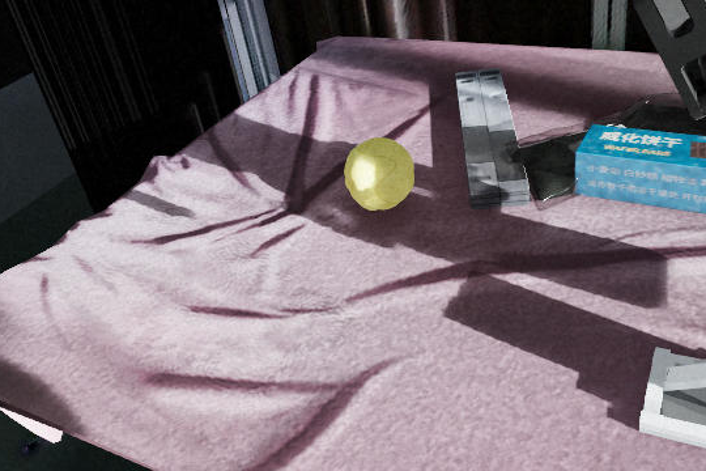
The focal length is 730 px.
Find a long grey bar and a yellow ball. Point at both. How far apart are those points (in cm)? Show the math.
Long grey bar: pixel (507, 183), depth ~ 69.1 cm
Yellow ball: pixel (365, 172), depth ~ 67.2 cm
Difference across the image ~ 13.5 cm
Depth difference = 69.1 - 67.2 = 1.9 cm
Total distance = sqrt(difference across the image**2 + depth difference**2) = sqrt(13.5**2 + 1.9**2) = 13.6 cm
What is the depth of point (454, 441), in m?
0.483
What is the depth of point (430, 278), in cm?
62.1
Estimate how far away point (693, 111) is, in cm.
30.1
